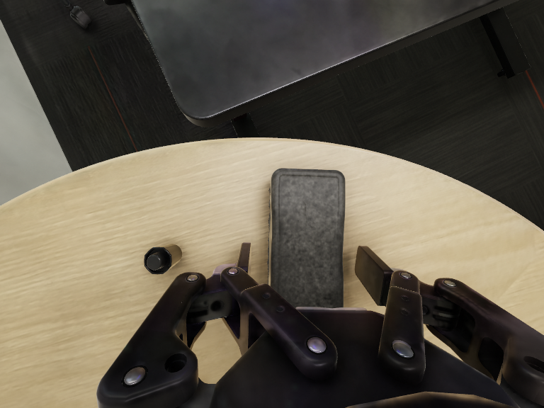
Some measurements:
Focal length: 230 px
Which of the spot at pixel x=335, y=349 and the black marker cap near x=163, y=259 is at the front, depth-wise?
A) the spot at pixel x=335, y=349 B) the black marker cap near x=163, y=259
A) the spot at pixel x=335, y=349
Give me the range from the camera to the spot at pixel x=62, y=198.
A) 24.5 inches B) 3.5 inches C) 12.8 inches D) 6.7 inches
D) 6.7 inches
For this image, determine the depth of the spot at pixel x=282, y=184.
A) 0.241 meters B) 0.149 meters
B) 0.149 meters
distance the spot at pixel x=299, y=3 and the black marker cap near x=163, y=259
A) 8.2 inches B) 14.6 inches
A) 8.2 inches
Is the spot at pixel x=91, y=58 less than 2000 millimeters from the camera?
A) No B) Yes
B) Yes
